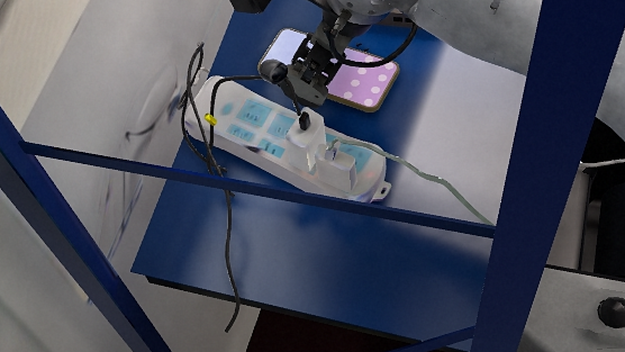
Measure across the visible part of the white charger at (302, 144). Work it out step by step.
Physical size ≈ 6.5 cm
Edge pixels: (291, 165), (319, 114)
Size in pixels = √((319 − 291)² + (165 − 114)²) = 58 px
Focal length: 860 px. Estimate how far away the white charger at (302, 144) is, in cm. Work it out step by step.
Distance = focal length × physical size / size in pixels = 860 × 6.5 / 58 = 96.4 cm
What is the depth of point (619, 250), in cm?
136.8
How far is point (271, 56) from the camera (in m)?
1.040
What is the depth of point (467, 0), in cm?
71.0
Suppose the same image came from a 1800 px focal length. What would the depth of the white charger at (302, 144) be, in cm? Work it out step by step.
Distance = focal length × physical size / size in pixels = 1800 × 6.5 / 58 = 201.7 cm
